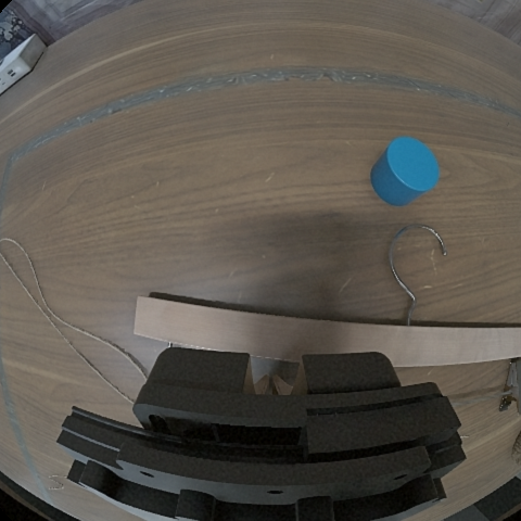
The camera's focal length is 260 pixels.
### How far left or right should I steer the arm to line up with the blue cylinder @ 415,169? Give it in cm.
9.1 centimeters right

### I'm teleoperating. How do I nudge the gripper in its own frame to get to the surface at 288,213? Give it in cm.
1.1 centimeters right, 9.1 centimeters up, 5.9 centimeters forward

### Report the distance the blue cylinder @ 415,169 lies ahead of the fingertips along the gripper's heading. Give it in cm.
4.2 centimeters

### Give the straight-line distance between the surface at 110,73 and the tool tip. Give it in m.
0.339 meters

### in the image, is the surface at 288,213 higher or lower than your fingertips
higher

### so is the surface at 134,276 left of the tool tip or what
yes

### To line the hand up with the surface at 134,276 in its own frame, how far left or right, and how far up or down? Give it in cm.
9.7 centimeters left, 5.5 centimeters up

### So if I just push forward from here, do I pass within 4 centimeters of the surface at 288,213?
no

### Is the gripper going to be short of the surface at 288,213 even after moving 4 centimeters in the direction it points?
yes

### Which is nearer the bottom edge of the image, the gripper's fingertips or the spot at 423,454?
the spot at 423,454

